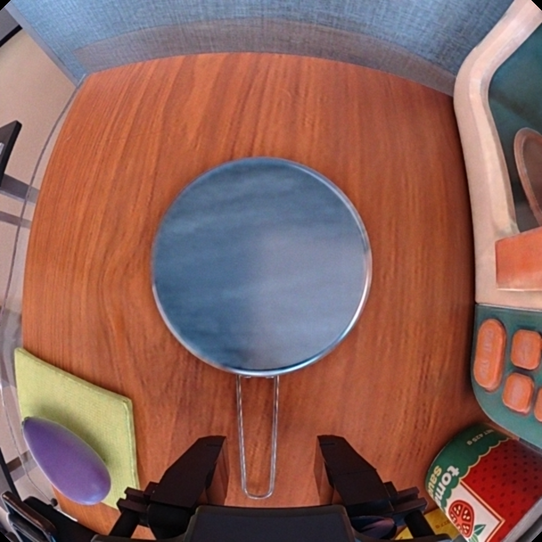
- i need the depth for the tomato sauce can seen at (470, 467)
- Roughly 8.3 cm.
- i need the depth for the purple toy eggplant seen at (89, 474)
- Roughly 7.9 cm.
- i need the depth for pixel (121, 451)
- Roughly 10.6 cm.
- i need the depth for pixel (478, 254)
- Roughly 11.6 cm.
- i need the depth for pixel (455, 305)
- Roughly 12.0 cm.
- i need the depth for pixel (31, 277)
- Roughly 12.2 cm.
